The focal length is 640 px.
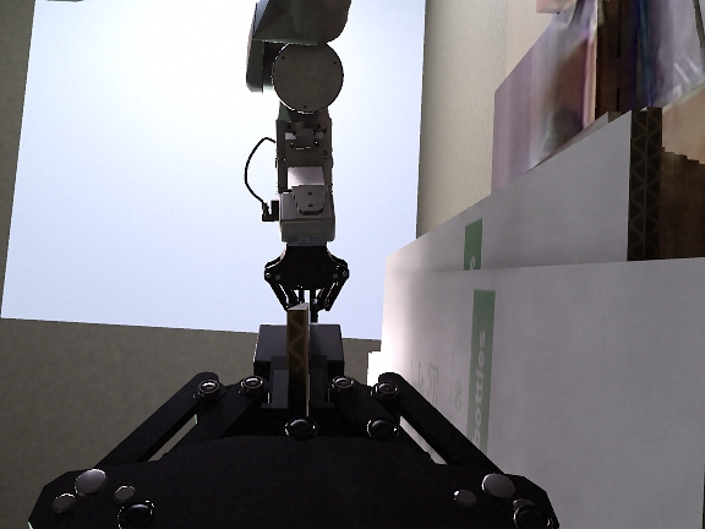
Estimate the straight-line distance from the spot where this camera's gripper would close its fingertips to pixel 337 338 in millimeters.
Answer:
19

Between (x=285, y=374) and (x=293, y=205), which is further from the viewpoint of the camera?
(x=293, y=205)

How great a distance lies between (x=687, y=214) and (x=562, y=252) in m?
0.070

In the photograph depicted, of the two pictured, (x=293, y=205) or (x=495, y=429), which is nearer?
(x=495, y=429)

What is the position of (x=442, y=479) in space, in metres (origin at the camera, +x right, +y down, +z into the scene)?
(0.016, 0.039, 0.118)

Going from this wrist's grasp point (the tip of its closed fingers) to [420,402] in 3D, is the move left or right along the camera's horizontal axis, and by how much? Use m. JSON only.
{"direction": "right", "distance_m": 0.029}

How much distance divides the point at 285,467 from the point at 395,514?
22 millimetres

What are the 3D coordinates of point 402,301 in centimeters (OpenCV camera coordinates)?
(4.2, 3.2, 55.1)

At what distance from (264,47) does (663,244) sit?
1.458ft

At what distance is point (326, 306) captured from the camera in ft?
2.244

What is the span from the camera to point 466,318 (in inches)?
12.67

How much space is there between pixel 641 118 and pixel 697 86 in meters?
1.925

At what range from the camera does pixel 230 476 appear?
11.6 cm

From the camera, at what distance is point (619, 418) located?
0.533 ft

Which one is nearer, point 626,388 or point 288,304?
point 626,388

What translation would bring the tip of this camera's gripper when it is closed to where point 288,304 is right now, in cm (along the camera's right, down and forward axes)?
(-5.4, 2.2, 50.2)

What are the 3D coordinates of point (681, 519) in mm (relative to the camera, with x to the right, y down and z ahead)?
(67, 52, 135)

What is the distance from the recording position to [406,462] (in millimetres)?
122

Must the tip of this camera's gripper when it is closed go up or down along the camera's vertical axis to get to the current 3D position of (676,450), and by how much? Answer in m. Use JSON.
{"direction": "down", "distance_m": 0.018}

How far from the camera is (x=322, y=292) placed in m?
0.680

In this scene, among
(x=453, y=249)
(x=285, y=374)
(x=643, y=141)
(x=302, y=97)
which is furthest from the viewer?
(x=302, y=97)

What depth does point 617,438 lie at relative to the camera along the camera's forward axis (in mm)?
163

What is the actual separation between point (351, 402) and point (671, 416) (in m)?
0.068

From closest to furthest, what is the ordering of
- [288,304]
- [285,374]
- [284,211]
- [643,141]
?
[285,374]
[643,141]
[284,211]
[288,304]

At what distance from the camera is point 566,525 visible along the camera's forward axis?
0.190 m

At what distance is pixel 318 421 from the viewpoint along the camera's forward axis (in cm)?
13.9

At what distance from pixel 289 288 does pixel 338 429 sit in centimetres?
53.9
